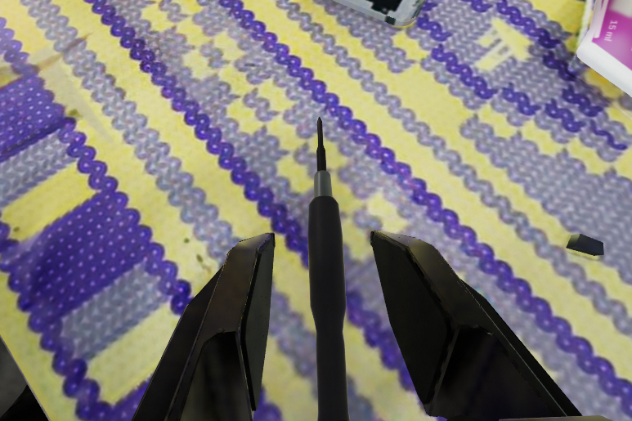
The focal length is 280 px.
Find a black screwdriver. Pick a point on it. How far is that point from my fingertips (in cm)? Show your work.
Where the fingertips would meet: at (323, 238), depth ≈ 10.3 cm
Black screwdriver: at (326, 231), depth ≈ 10.4 cm
Forward = object depth - fingertip depth = 10.4 - 10.3 = 0.1 cm
Right of the fingertips ≈ 0.2 cm
Down from the fingertips ≈ -0.2 cm
Total distance = √(forward² + right² + down²) = √(0.1² + 0.2² + (-0.2)²) = 0.3 cm
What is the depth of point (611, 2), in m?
0.140
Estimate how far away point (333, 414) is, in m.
0.089
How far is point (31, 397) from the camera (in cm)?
16.5
